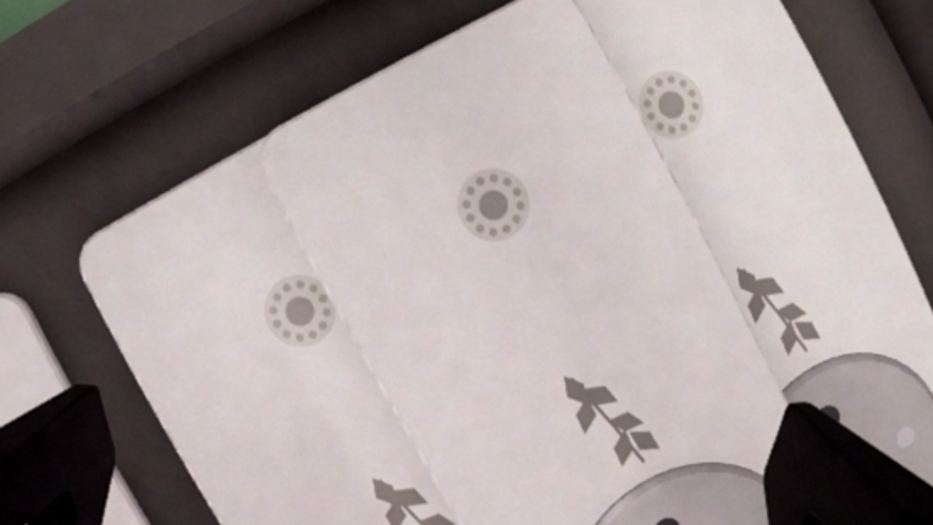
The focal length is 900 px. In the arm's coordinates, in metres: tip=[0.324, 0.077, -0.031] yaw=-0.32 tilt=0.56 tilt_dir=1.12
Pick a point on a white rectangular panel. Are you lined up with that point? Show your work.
White rectangular panel: at (603, 512)
Going straight down, the gripper lands at: (417, 372)
Error right in the picture ≈ 0.039 m
Error up in the picture ≈ -0.028 m
Picture right, in the arm's axes = (cos(yaw), sin(yaw)) = (cos(-0.32), sin(-0.32)) = (0.949, -0.315)
Picture up, in the arm's axes = (-sin(yaw), cos(yaw)) = (0.315, 0.949)
Move = error right * picture right + error up * picture up = 0.039 * (0.949, -0.315) + (-0.028) * (0.315, 0.949) = (0.028, -0.039) m
Target = tip + move = (0.324, 0.077) + (0.028, -0.039) = (0.352, 0.038) m
Length of the move = sqrt(0.028^2 + (-0.039)^2) = 0.048 m
Lined up (within 0.02 m)? 0.048 >= 0.02, so no
